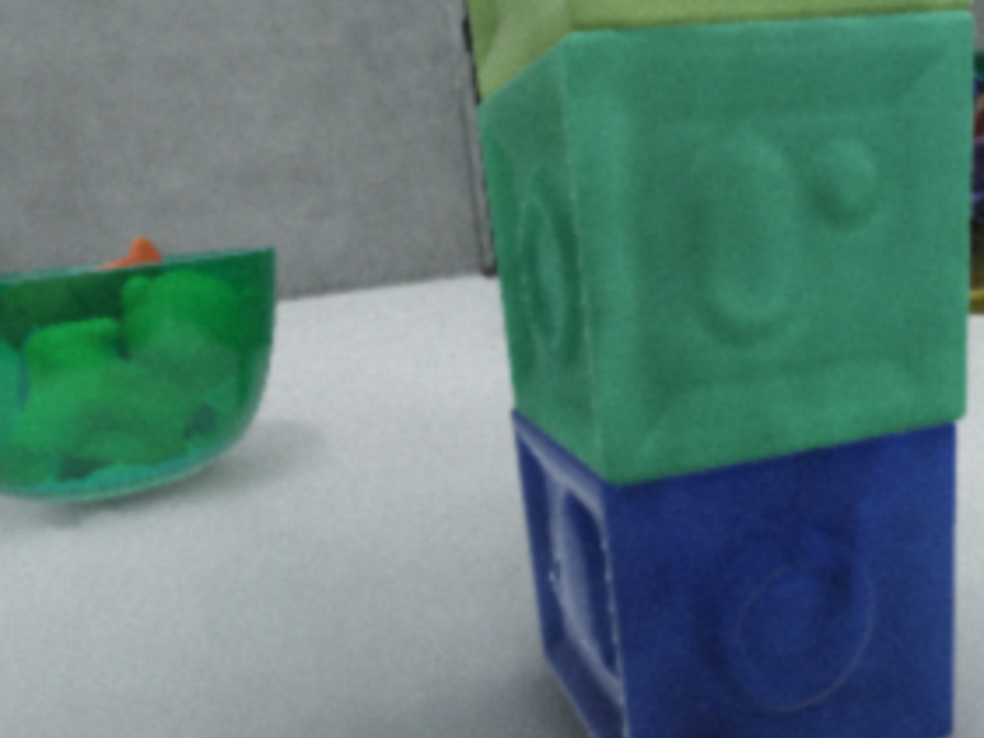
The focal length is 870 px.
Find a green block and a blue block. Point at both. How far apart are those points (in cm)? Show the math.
Green block: at (824, 225), depth: about 11.2 cm
Blue block: at (709, 624), depth: about 12.3 cm
Difference in the image plane: about 5.5 cm
Depth difference = 12.3 - 11.2 = 1.1 cm
Straight-line distance = sqrt(difference in the image plane^2 + depth difference^2) = sqrt(5.5^2 + 1.1^2) = 5.6 cm
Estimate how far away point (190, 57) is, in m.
1.040
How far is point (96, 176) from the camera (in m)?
1.029
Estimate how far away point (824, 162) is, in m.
0.110
